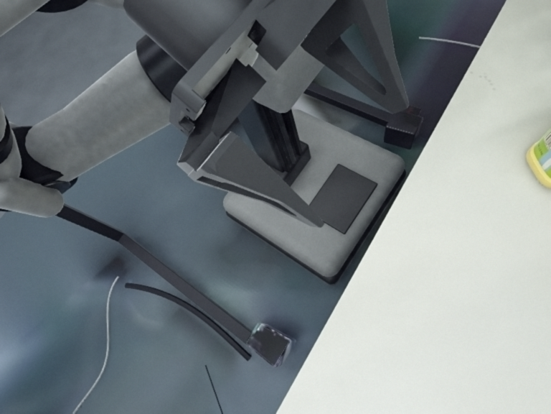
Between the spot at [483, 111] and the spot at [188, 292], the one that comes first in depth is the spot at [483, 111].
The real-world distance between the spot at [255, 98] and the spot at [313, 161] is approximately 547 millimeters.
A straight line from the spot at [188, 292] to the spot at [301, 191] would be 533 millimeters long.
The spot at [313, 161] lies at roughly 1161 millimeters from the camera.
